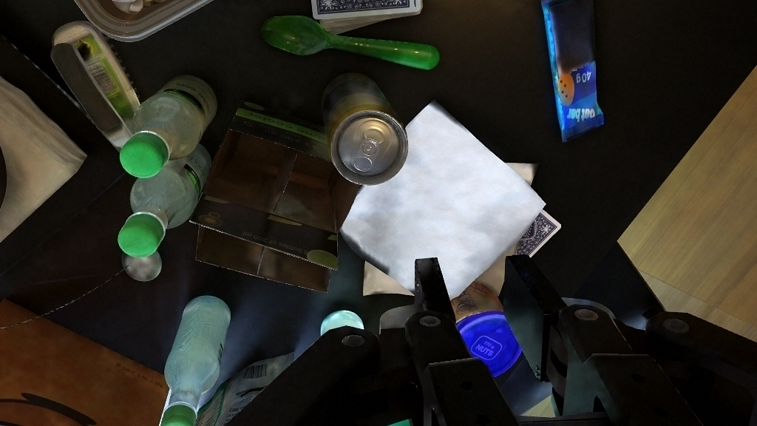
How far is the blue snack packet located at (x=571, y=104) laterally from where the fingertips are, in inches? right 6.7
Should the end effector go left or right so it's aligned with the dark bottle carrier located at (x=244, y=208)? left
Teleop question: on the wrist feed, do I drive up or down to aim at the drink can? up
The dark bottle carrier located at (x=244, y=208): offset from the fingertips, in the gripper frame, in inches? left 4.9; down 1.9; forward 9.2
